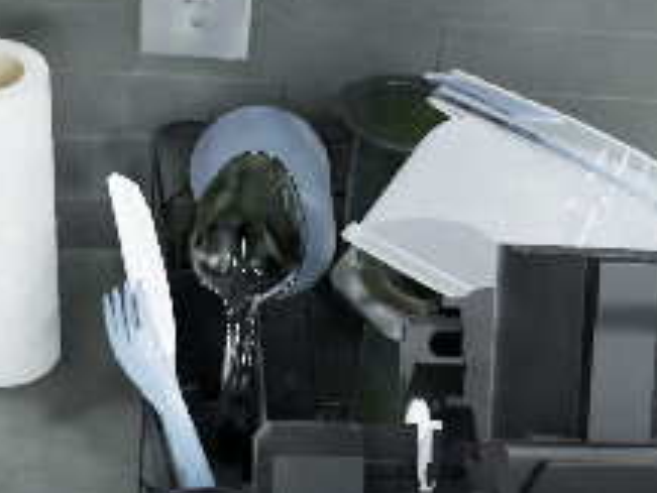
Could you estimate how far the serving spoon @ x=243, y=243 is from the camera? 68.2 cm
Say the depth of pixel x=449, y=322. 47.2 cm
does the blue fork @ x=152, y=361 sit further than 100 cm away from the lens no
Distance of pixel x=46, y=249 from the lens? 80.4 cm
Which sits in front relative to the camera, pixel x=643, y=391 or pixel x=4, y=440? pixel x=643, y=391
